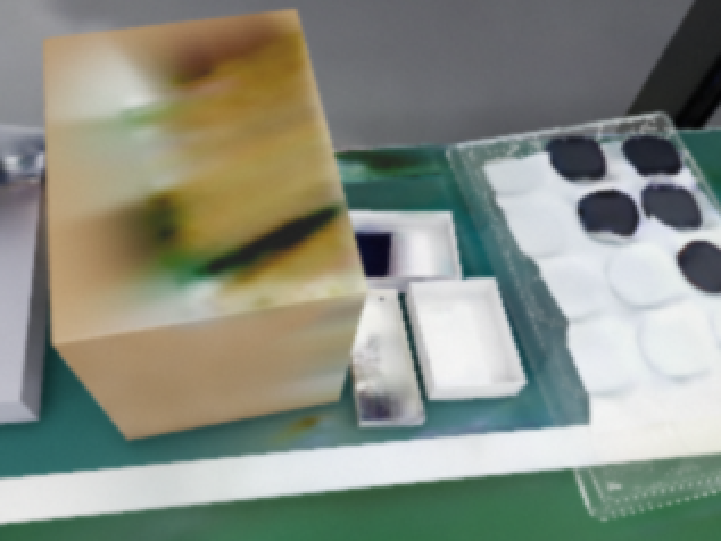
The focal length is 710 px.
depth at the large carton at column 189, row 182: 57.5 cm
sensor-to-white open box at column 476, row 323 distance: 86.0 cm
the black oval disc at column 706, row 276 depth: 91.1 cm
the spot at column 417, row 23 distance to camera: 227.4 cm
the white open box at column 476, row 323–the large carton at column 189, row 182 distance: 42.0 cm
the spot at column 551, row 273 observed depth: 90.2 cm
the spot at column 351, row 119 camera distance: 204.9 cm
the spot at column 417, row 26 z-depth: 226.8 cm
